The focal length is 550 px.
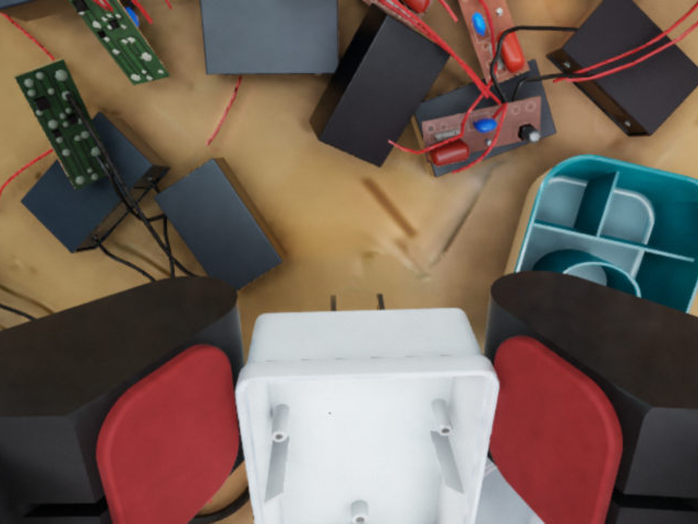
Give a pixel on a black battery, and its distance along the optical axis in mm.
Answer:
[375,98], 190 mm

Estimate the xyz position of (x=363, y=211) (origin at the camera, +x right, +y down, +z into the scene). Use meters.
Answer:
(0.006, -0.021, 0.227)

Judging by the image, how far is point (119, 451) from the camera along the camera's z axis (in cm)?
8.6

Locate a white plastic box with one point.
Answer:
(392, 382)

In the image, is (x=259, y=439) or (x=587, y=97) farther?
(x=587, y=97)

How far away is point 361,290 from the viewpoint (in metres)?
0.234

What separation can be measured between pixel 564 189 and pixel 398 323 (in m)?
0.133

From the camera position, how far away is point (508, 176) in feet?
0.732

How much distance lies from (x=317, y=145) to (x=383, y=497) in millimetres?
133

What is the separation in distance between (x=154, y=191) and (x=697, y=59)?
223 mm

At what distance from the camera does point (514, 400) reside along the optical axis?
10.6 centimetres

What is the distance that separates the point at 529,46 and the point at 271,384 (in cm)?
16.5

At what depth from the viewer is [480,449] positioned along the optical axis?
0.118 meters

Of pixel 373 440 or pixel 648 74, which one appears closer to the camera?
pixel 373 440

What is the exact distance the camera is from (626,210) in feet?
0.731

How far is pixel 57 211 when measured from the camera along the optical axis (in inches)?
8.19

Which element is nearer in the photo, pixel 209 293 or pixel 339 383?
pixel 209 293

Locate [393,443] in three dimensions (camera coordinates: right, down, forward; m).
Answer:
(0.012, 0.050, 0.151)

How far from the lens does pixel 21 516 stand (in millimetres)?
88

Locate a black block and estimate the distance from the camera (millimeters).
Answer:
[205,193], 208 millimeters
